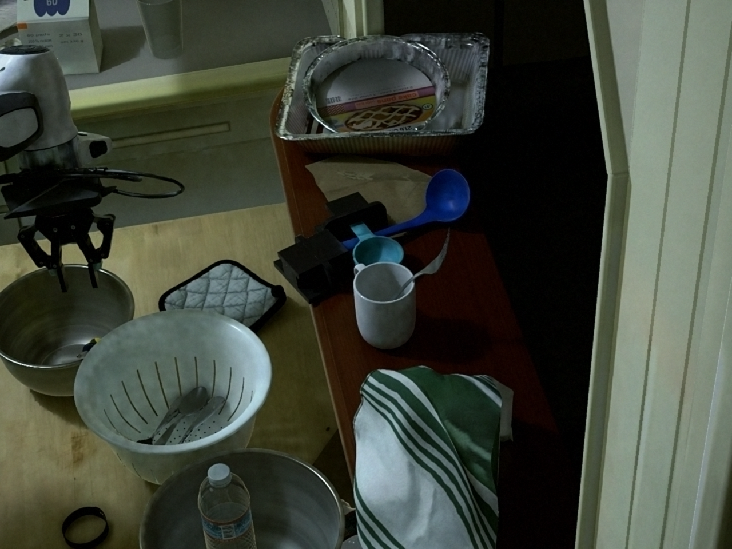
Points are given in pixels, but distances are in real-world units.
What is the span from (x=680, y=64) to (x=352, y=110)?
4.853ft

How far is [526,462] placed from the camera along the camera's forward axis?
200.0cm

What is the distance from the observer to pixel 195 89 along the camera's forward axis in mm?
2882

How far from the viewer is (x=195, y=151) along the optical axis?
3.047 m

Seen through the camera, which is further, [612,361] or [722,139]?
[612,361]

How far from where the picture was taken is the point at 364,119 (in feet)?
8.226

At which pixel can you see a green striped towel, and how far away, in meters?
[417,411], 1.873 meters

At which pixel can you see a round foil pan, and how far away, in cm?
[391,94], 254.0 cm

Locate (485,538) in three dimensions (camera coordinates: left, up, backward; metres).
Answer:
(-0.138, -0.307, -1.840)

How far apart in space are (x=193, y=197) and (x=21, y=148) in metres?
1.052

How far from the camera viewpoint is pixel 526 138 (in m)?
3.341

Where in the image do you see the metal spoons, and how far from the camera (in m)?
(191,402), 2.263 m

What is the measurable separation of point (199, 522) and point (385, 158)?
0.673 m

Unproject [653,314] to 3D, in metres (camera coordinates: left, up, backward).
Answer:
(-0.221, -0.031, -1.222)

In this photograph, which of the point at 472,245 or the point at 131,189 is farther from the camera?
the point at 131,189

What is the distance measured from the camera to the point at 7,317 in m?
2.352

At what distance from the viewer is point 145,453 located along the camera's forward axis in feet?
6.702

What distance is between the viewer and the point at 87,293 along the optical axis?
2.399 metres

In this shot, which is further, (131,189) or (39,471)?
(131,189)

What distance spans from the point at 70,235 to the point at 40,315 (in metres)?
0.236
